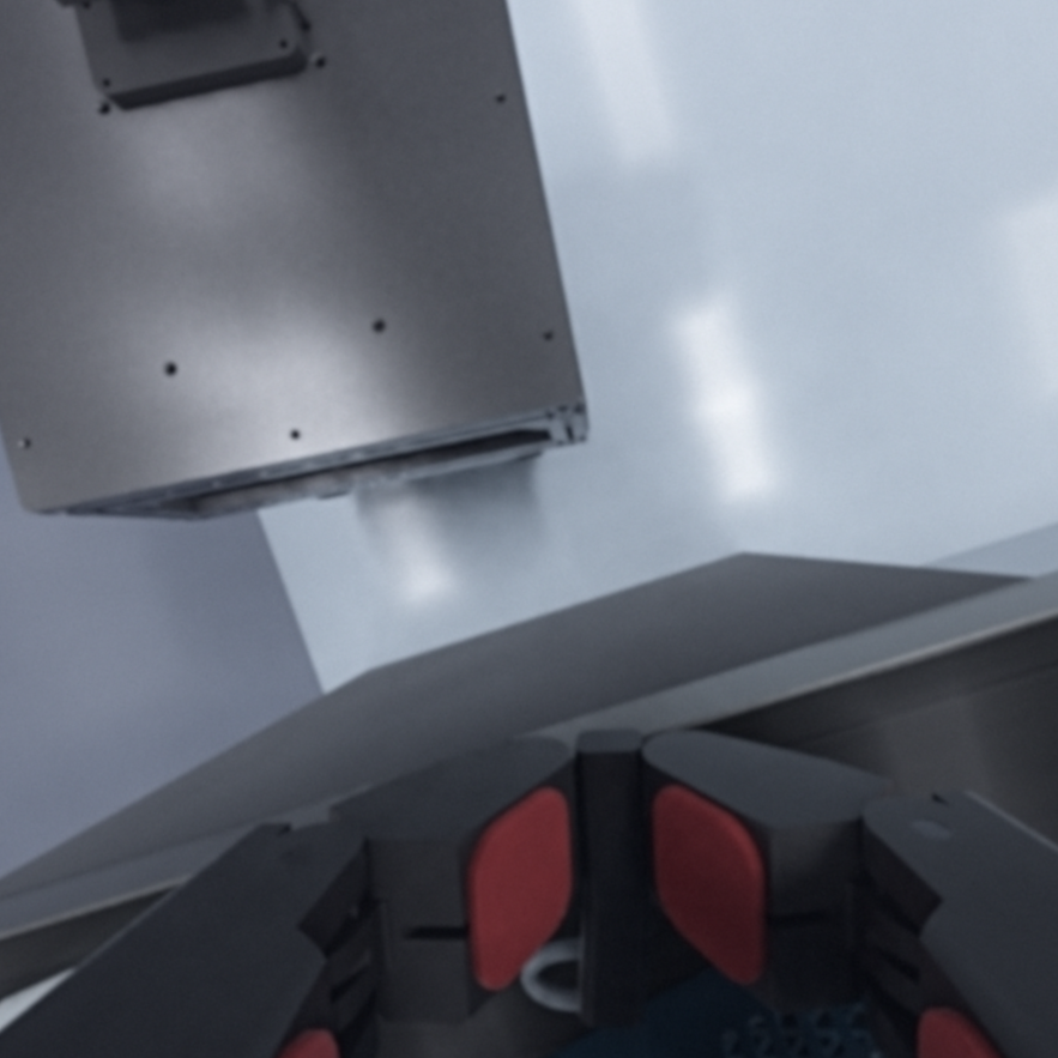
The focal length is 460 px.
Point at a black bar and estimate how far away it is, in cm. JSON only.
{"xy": [605, 811], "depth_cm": 12.5}
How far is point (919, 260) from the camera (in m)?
0.80
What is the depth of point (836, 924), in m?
0.09
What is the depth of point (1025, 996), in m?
0.05
